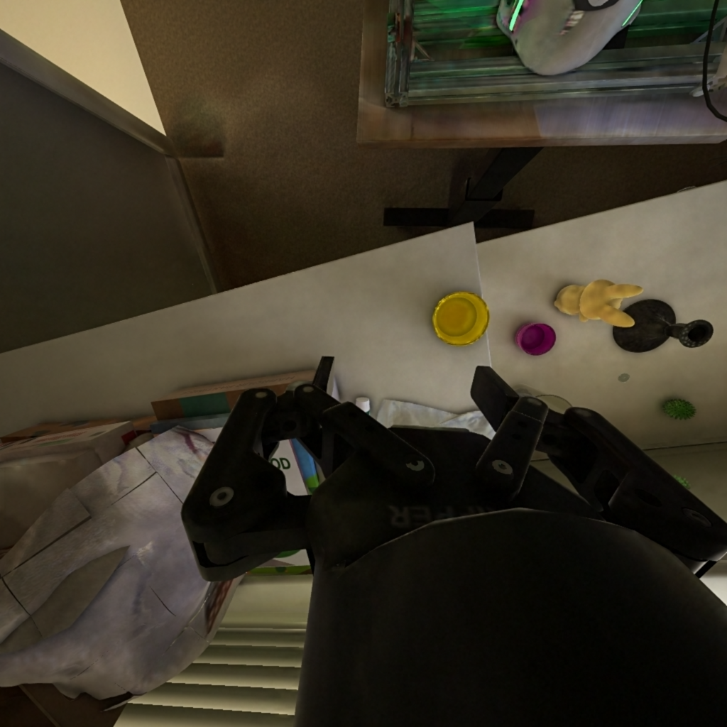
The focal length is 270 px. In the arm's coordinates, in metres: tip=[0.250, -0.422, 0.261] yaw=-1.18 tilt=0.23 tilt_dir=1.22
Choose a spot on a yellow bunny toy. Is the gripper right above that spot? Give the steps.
Yellow bunny toy: at (602, 301)
Going straight down, the gripper lands at: (402, 330)
Offset right in the image ≈ 0.290 m
Offset up in the image ≈ 0.053 m
Image right, in the arm's axes = (cos(yaw), sin(yaw)) = (cos(-1.18), sin(-1.18)) = (0.381, -0.925)
Image up, in the arm's axes = (-sin(yaw), cos(yaw)) = (0.925, 0.381)
Move = offset right × image right + offset up × image up = 0.290 × (0.381, -0.925) + 0.053 × (0.925, 0.381) = (0.160, -0.248) m
Goal = tip + move = (0.250, -0.422) + (0.160, -0.248) = (0.410, -0.670) m
Length of the move = √(0.160² + (-0.248)²) = 0.295 m
Lined up (within 0.02 m)? 0.295 ≥ 0.02, so no
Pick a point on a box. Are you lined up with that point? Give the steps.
Box: at (113, 440)
Going straight down, the gripper lands at: (402, 330)
Offset right in the image ≈ -0.356 m
Offset up in the image ≈ -0.166 m
Image right, in the arm's axes = (cos(yaw), sin(yaw)) = (cos(-1.18), sin(-1.18)) = (0.381, -0.925)
Image up, in the arm's axes = (-sin(yaw), cos(yaw)) = (0.925, 0.381)
Move = offset right × image right + offset up × image up = -0.356 × (0.381, -0.925) + (-0.166) × (0.925, 0.381) = (-0.289, 0.266) m
Goal = tip + move = (0.250, -0.422) + (-0.289, 0.266) = (-0.039, -0.156) m
Length of the move = √((-0.289)² + 0.266²) = 0.393 m
Lined up (within 0.02 m)? 0.393 ≥ 0.02, so no
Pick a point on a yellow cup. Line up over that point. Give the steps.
Yellow cup: at (449, 323)
Going straight down, the gripper lands at: (402, 330)
Offset right in the image ≈ 0.055 m
Offset up in the image ≈ 0.014 m
Image right, in the arm's axes = (cos(yaw), sin(yaw)) = (cos(-1.18), sin(-1.18)) = (0.381, -0.925)
Image up, in the arm's axes = (-sin(yaw), cos(yaw)) = (0.925, 0.381)
Move = offset right × image right + offset up × image up = 0.055 × (0.381, -0.925) + 0.014 × (0.925, 0.381) = (0.034, -0.046) m
Goal = tip + move = (0.250, -0.422) + (0.034, -0.046) = (0.284, -0.468) m
Length of the move = √(0.034² + (-0.046)²) = 0.057 m
Lined up before the move (within 0.02 m)? 0.057 ≥ 0.02, so no
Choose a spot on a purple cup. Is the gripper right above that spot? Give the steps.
Purple cup: at (529, 339)
Going straight down, the gripper lands at: (402, 330)
Offset right in the image ≈ 0.245 m
Offset up in the image ≈ -0.026 m
Image right, in the arm's axes = (cos(yaw), sin(yaw)) = (cos(-1.18), sin(-1.18)) = (0.381, -0.925)
Image up, in the arm's axes = (-sin(yaw), cos(yaw)) = (0.925, 0.381)
Move = offset right × image right + offset up × image up = 0.245 × (0.381, -0.925) + (-0.026) × (0.925, 0.381) = (0.069, -0.237) m
Goal = tip + move = (0.250, -0.422) + (0.069, -0.237) = (0.319, -0.659) m
Length of the move = √(0.069² + (-0.237)²) = 0.247 m
Lined up (within 0.02 m)? 0.247 ≥ 0.02, so no
